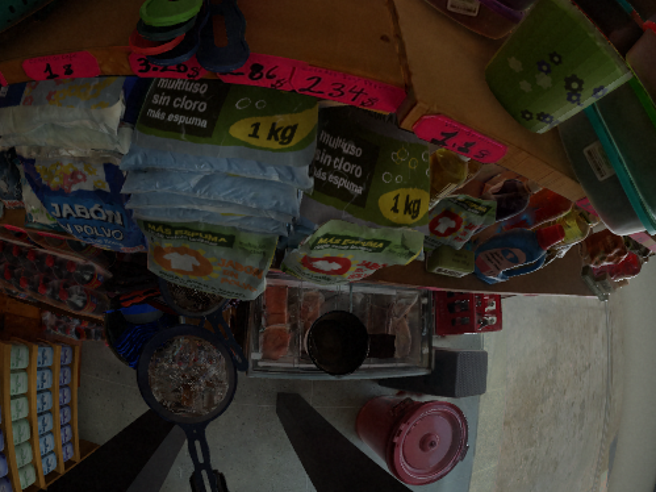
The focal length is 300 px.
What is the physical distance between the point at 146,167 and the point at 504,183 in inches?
20.23

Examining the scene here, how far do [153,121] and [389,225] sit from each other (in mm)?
262

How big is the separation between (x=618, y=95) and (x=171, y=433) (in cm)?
119.9

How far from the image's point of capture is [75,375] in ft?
3.701

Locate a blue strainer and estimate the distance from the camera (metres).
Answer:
(197, 425), 0.326 metres

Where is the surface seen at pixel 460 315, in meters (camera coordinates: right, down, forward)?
(0.663, 0.344, 1.360)

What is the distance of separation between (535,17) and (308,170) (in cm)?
21.3

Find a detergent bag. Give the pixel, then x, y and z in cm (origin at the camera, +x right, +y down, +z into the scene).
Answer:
(339, 265), at (1.4, 2.3, 35.6)

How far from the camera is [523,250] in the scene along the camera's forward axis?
0.447 meters

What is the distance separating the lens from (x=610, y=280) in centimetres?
66.1

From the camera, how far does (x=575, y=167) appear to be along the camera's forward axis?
0.168m

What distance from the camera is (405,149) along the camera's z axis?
1.134ft

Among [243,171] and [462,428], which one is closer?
[243,171]

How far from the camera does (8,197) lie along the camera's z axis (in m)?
0.313

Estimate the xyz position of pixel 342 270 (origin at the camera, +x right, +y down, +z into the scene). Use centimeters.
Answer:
(1.8, 3.0, 36.9)

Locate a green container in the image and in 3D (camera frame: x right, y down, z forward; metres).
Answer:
(521, 79), at (0.119, -0.103, 0.137)

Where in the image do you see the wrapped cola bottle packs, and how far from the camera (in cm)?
(80, 295), 54.5 cm

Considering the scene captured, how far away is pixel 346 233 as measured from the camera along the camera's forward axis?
31.6cm

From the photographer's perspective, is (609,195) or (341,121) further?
(341,121)

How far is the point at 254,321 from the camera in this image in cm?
120.6

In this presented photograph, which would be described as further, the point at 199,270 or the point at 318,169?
the point at 199,270
